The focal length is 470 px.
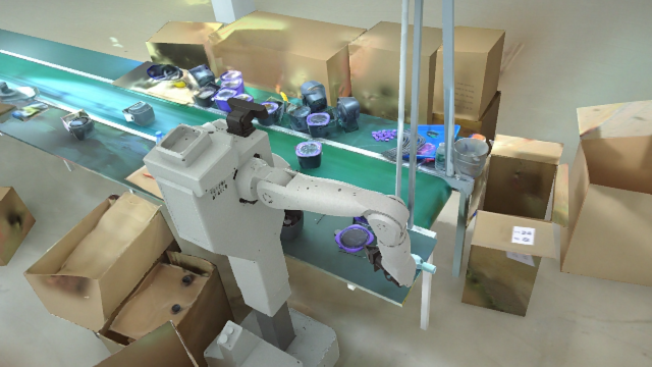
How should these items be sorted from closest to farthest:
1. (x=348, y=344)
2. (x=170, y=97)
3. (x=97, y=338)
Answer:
(x=348, y=344)
(x=97, y=338)
(x=170, y=97)

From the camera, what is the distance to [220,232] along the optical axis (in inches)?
64.42

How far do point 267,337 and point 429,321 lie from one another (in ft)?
3.127

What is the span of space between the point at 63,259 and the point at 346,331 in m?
1.601

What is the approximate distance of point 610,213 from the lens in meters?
2.508

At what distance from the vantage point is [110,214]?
8.700 ft

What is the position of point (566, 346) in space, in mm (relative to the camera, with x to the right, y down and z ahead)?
(1283, 865, 2504)

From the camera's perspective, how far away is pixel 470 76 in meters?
2.931

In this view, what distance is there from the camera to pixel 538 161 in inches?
98.84

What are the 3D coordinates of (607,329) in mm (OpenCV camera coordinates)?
(1529, 794, 2553)

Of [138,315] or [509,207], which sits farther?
[509,207]

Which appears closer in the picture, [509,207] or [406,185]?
[406,185]

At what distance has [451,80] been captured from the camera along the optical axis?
215.8 centimetres

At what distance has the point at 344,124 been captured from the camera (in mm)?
2973

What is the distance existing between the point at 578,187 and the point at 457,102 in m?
0.883

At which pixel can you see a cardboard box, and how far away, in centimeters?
(66, 295), 234.0 centimeters

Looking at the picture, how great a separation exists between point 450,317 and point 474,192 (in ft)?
2.442

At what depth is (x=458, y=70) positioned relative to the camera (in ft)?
9.671
